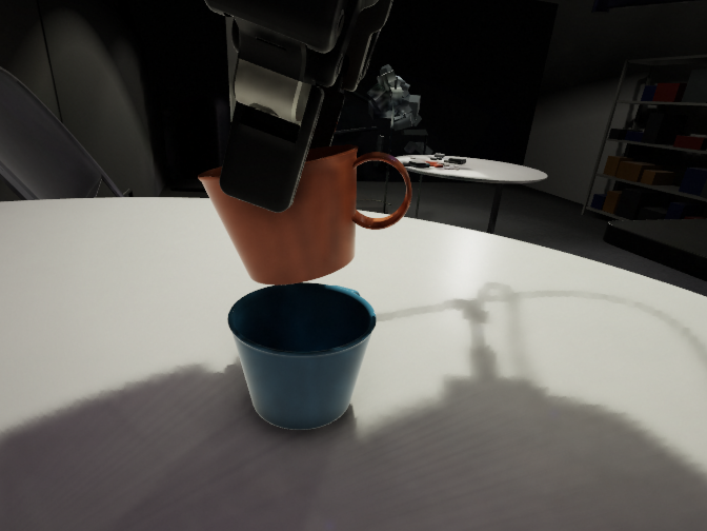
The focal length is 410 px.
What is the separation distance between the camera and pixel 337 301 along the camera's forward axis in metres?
0.190

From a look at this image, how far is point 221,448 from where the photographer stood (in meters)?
0.152

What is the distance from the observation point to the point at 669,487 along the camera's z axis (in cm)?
14.7

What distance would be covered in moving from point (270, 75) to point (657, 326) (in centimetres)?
28.4

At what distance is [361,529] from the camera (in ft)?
0.412

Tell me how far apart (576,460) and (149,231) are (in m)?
0.361

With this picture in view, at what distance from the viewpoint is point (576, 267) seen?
0.358 m

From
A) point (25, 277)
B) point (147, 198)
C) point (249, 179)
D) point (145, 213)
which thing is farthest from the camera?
point (147, 198)

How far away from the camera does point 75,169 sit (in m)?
0.790

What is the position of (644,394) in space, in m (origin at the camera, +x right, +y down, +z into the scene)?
(0.141, 0.063, 0.197)

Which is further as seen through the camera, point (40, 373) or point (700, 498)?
point (40, 373)

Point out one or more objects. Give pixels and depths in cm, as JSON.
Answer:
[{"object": "orange mug", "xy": [283, 252], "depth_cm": 14.1}, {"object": "blue mug", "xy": [309, 323], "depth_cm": 19.6}]

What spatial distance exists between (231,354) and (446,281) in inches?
6.67

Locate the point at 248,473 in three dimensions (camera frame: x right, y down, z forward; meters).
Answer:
(-0.036, 0.072, 0.142)

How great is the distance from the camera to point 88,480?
0.446 feet

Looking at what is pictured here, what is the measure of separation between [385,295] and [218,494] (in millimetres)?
170

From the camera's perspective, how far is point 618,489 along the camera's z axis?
5.69 inches

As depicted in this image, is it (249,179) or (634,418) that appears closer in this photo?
(249,179)
